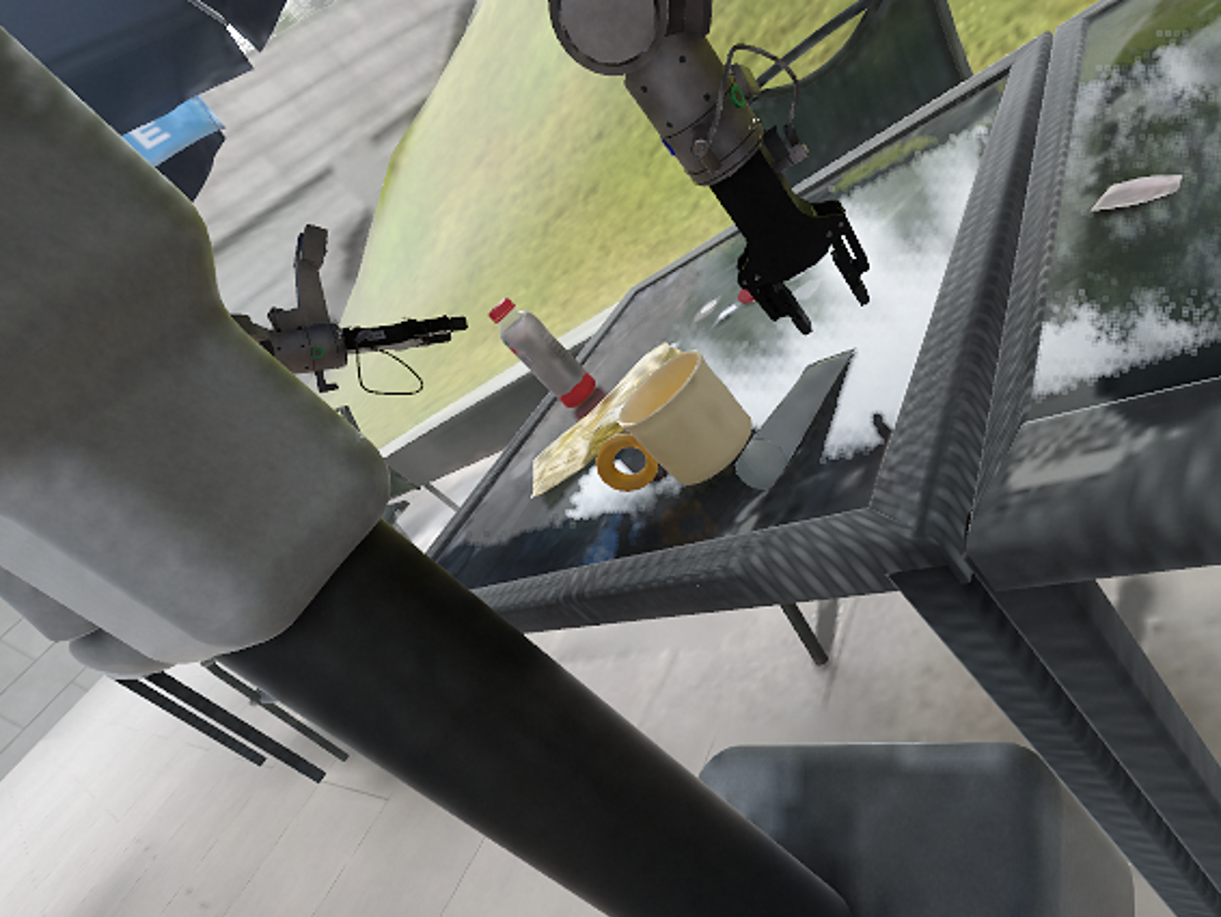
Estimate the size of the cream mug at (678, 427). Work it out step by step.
True size ≈ 13.9 cm
Edges: (606, 484), (728, 388)
Size in the image = √((728 - 606)² + (484 - 388)²) = 155 px
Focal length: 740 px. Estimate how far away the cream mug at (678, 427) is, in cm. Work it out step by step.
Distance = focal length × true size / size in the image = 740 × 13.9 / 155 = 66.4 cm
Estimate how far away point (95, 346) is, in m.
0.358
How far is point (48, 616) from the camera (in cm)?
61.9
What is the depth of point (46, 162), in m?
0.346
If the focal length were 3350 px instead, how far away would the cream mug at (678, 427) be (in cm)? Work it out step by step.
Distance = focal length × true size / size in the image = 3350 × 13.9 / 155 = 300.4 cm
